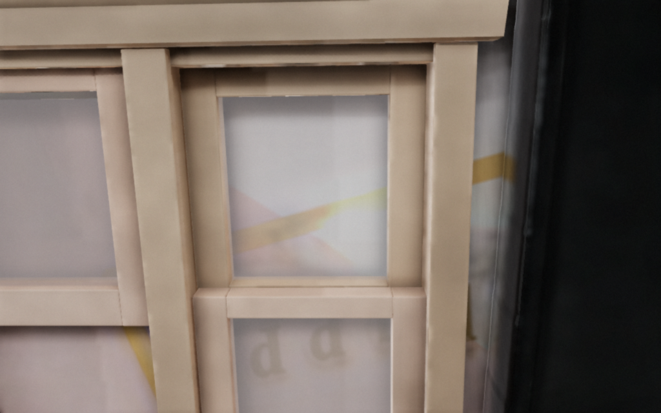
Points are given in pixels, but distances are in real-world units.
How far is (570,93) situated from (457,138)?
2.4 centimetres

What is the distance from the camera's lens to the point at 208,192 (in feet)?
0.41

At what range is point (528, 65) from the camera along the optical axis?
0.11 meters

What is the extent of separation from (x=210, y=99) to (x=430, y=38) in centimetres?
5.0

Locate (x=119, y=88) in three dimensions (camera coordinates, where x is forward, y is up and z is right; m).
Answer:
(0.114, 0.026, -0.046)

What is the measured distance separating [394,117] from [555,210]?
4.0 centimetres

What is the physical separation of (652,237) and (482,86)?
0.05 metres

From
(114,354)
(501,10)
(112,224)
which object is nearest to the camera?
(501,10)

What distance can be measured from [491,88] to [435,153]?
2.7 centimetres

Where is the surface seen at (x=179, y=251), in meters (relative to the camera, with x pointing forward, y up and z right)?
(0.116, -0.010, -0.033)

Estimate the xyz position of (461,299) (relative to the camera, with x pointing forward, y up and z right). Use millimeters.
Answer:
(116, -20, 29)

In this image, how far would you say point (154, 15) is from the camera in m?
0.10

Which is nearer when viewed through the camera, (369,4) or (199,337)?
(369,4)

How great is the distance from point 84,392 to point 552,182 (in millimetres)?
132

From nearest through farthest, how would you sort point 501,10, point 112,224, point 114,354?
point 501,10, point 112,224, point 114,354

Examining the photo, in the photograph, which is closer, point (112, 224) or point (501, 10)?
point (501, 10)

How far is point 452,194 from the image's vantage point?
0.11 meters

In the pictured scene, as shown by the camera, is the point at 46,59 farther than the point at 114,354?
No

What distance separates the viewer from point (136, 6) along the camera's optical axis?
10.3 centimetres

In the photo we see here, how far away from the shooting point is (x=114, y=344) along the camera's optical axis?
0.14 meters

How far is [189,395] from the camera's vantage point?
0.12 m

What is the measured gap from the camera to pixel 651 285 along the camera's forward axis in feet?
0.38

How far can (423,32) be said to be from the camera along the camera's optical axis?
10.2cm
